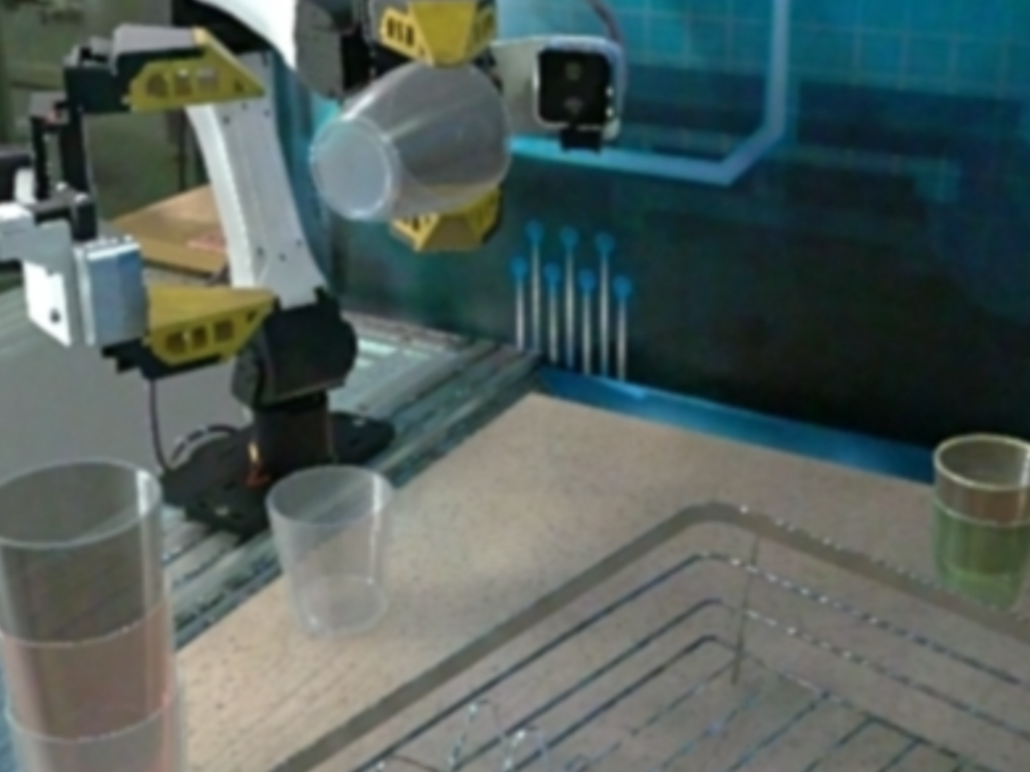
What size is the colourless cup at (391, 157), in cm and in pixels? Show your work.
Physical size ≈ 9.7 cm
Edges: (321, 192), (503, 102)
Size in the image = √((503 - 321)² + (192 - 102)²) = 203 px
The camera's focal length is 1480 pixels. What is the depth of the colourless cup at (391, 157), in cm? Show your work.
Depth = focal length × physical size / size in the image = 1480 × 9.7 / 203 = 70.7 cm
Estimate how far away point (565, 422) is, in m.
1.283
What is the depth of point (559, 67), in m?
0.765
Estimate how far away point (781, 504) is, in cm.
114.0
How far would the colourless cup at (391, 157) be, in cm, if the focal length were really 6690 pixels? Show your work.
Depth = focal length × physical size / size in the image = 6690 × 9.7 / 203 = 319.7 cm
